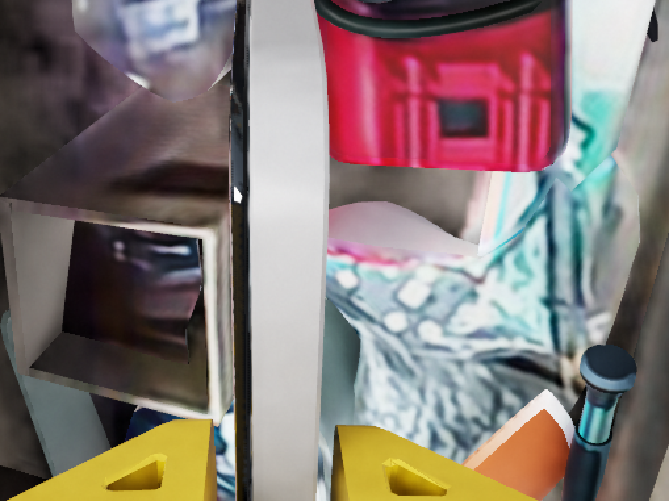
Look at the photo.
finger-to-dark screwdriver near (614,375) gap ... 23.2 cm
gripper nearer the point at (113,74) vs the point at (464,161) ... the point at (464,161)
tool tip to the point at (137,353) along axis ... 16.4 cm
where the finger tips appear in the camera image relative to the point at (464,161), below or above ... below
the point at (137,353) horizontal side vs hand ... left
